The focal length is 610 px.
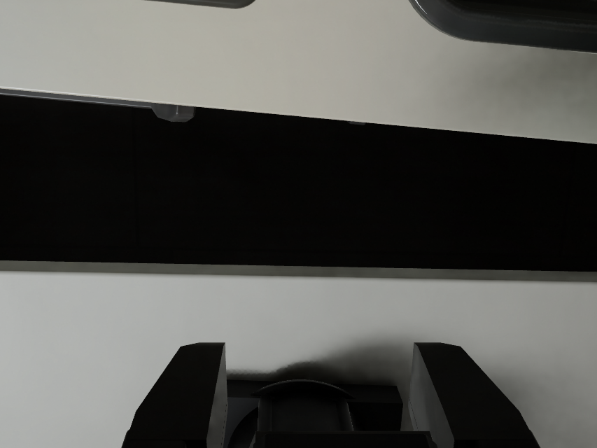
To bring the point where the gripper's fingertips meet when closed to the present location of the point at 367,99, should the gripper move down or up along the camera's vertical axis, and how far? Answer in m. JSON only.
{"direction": "up", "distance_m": 0.095}

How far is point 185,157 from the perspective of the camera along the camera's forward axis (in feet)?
2.730

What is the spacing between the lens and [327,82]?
26.7cm

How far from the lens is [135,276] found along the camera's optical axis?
0.405 metres

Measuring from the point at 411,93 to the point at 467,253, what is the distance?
645 mm

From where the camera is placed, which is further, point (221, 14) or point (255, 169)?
point (255, 169)

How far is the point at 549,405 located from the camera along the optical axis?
1.431 feet

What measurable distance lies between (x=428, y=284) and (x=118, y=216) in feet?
1.823

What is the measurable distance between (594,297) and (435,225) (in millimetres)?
451

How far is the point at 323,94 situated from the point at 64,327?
256mm

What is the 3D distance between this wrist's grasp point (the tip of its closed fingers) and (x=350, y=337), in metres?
0.254

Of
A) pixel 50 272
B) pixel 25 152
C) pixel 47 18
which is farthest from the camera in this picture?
pixel 25 152

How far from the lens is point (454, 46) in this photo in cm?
26.5

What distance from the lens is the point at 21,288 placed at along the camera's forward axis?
404 millimetres

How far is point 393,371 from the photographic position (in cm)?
42.6

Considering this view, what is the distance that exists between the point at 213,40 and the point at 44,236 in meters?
0.680

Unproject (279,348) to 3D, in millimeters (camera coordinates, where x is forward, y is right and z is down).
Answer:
(420, -13, 85)

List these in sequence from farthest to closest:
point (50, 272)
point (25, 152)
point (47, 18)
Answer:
point (25, 152)
point (50, 272)
point (47, 18)

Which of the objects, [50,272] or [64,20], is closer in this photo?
[64,20]

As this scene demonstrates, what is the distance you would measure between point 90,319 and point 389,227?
530mm

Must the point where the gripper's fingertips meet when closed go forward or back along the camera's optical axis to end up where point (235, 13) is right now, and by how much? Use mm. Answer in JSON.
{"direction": "forward", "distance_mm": 89}

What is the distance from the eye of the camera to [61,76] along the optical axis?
0.862ft

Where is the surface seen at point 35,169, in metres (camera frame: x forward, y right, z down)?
(0.830, -0.360, -0.075)

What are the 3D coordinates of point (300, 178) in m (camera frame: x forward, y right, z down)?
(0.844, 0.003, -0.063)

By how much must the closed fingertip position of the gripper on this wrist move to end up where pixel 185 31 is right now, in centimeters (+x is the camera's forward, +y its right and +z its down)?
(9.0, -5.4, -12.2)

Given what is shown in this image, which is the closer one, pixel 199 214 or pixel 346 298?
pixel 346 298

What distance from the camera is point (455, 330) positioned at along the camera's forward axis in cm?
42.0
